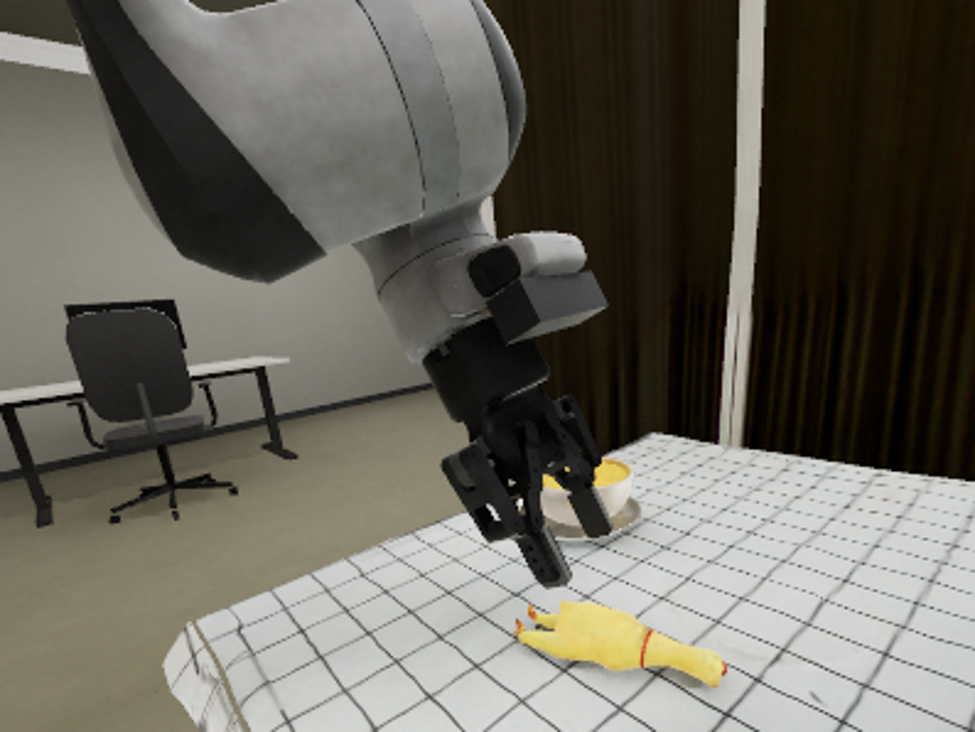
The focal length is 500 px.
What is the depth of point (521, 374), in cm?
30.7
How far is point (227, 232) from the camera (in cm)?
20.0
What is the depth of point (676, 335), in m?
0.972
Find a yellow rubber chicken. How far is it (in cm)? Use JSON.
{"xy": [598, 625], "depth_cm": 33.6}
